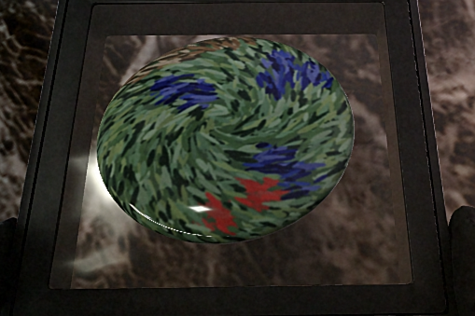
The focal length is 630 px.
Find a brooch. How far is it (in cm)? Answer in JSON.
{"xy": [230, 150], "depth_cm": 10.1}
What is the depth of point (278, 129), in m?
0.103
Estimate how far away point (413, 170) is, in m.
0.106
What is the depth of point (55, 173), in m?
0.105
